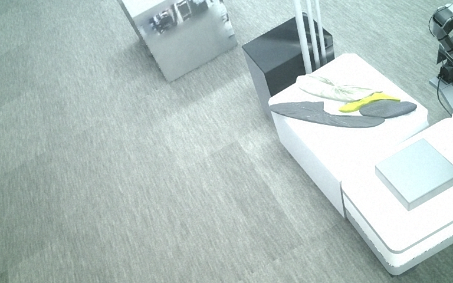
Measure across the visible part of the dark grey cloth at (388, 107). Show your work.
Actual size ≈ 11.8 cm
Opposite edges: (387, 119), (389, 99)
Size in the image = √((389 - 387)² + (119 - 99)²) = 20 px
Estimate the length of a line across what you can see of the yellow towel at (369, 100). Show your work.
Actual size ≈ 29.7 cm
Opposite edges: (338, 108), (391, 96)
Size in the image = √((391 - 338)² + (108 - 96)²) = 54 px
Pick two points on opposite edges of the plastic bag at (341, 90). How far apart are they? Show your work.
Actual size ≈ 45.0 cm
Opposite edges: (296, 81), (368, 96)
Size in the image = √((368 - 296)² + (96 - 81)²) = 74 px
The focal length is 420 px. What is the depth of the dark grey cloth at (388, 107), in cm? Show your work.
Distance = focal length × actual size / size in the image = 420 × 11.8 / 20 = 247.8 cm
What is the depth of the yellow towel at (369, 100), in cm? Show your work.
Distance = focal length × actual size / size in the image = 420 × 29.7 / 54 = 231.0 cm
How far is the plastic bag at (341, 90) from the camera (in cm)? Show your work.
Distance = focal length × actual size / size in the image = 420 × 45.0 / 74 = 255.4 cm
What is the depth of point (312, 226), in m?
2.673
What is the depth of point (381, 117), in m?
2.309
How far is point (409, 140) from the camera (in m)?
2.207
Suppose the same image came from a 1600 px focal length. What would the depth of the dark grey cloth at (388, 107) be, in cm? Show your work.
Distance = focal length × actual size / size in the image = 1600 × 11.8 / 20 = 944.0 cm
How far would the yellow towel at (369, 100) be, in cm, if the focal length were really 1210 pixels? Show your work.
Distance = focal length × actual size / size in the image = 1210 × 29.7 / 54 = 665.5 cm
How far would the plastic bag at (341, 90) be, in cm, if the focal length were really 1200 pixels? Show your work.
Distance = focal length × actual size / size in the image = 1200 × 45.0 / 74 = 729.7 cm
